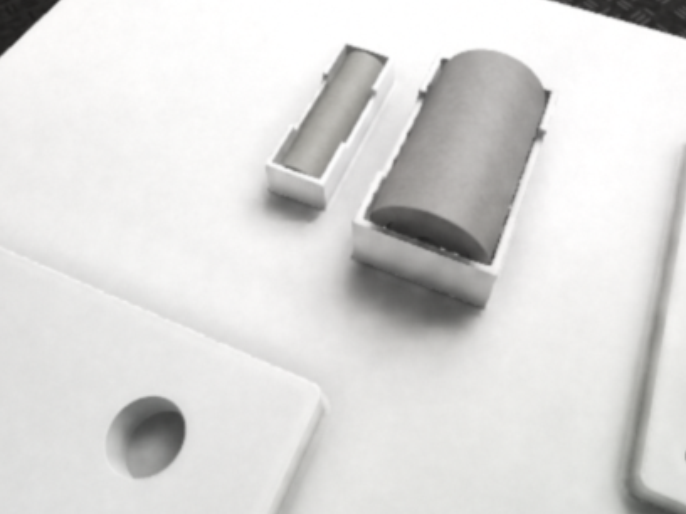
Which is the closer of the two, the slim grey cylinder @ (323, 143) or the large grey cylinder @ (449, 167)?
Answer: the large grey cylinder
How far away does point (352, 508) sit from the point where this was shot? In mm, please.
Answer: ~151 millimetres
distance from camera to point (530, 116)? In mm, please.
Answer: ~166 millimetres
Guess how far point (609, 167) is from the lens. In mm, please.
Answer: ~188 millimetres
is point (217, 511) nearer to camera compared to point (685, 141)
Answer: yes
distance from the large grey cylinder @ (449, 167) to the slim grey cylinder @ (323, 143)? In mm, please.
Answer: ~44 millimetres
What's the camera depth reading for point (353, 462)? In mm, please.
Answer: ~155 millimetres
